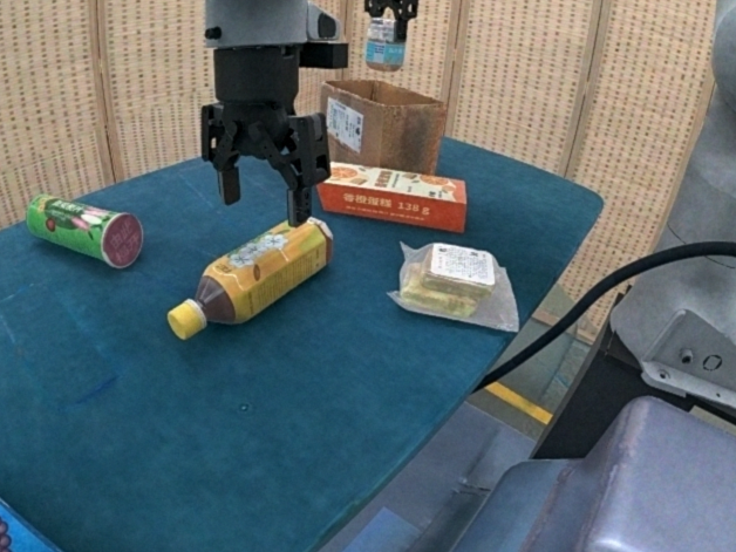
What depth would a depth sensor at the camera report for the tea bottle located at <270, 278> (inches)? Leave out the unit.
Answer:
16.2
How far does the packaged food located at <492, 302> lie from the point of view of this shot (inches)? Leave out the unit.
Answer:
16.7
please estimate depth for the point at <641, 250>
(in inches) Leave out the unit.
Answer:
47.0
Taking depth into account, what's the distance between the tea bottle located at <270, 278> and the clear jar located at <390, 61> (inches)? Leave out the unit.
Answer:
18.2
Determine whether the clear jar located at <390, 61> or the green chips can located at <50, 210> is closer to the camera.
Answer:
green chips can
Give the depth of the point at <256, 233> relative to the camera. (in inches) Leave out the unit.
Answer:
22.3
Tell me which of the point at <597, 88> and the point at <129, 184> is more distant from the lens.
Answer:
point at <597, 88>
